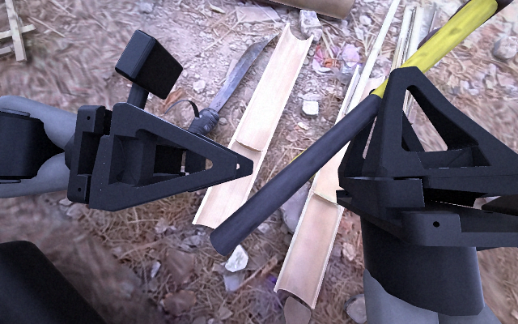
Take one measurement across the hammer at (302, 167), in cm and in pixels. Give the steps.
Actual size: about 16.5 cm
Opposite edges: (214, 248), (382, 96)
Size in pixels = sqrt((382 - 214)^2 + (248 - 96)^2) = 227 px
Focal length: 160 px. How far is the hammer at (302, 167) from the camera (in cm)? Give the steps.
Distance from the camera = focal length * actual size / size in pixels = 160 * 16.5 / 227 = 11.6 cm
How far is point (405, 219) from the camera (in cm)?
7.2
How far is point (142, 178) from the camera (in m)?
0.103
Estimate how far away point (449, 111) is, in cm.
9.4
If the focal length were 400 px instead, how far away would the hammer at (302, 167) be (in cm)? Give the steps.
Distance from the camera = focal length * actual size / size in pixels = 400 * 16.5 / 227 = 29.1 cm
